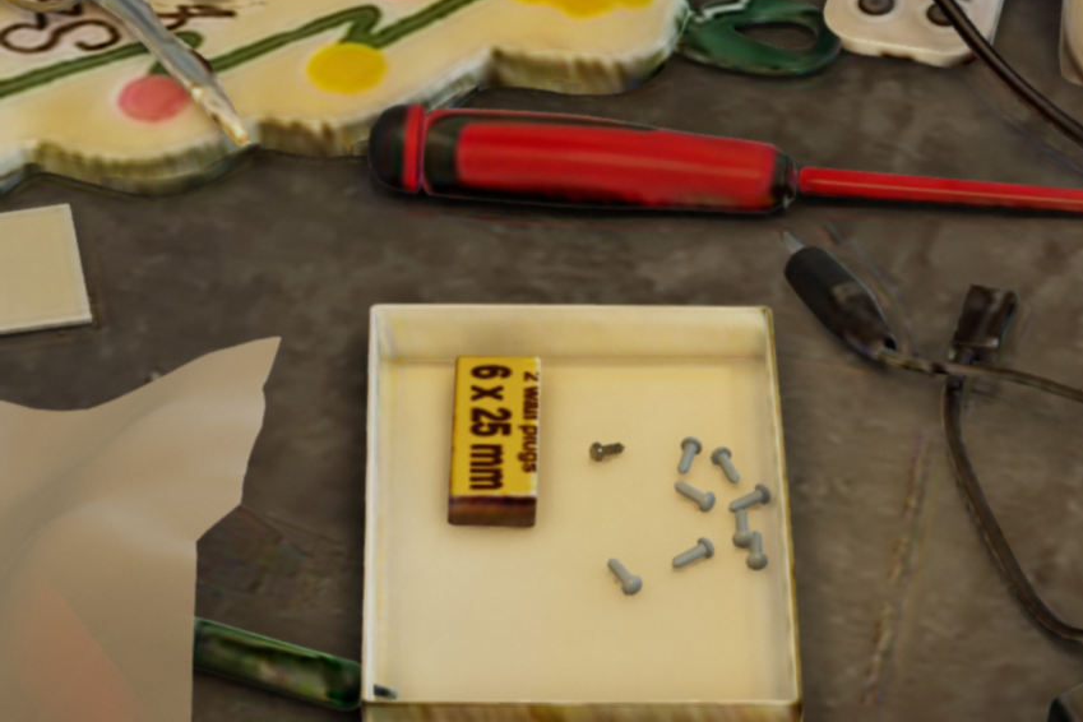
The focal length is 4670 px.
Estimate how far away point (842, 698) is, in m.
0.884
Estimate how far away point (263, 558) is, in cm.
90.8
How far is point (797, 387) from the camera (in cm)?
94.7
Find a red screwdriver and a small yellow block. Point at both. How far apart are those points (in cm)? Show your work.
Red screwdriver: pixel (763, 184), depth ≈ 97.6 cm
Small yellow block: pixel (490, 402), depth ≈ 92.8 cm
Offset in the image plane ≈ 7.1 cm
Depth offset = 97.6 − 92.8 = 4.8 cm
Distance = √(offset in the image plane² + depth offset²) = √(7.1² + 4.8²) = 8.6 cm
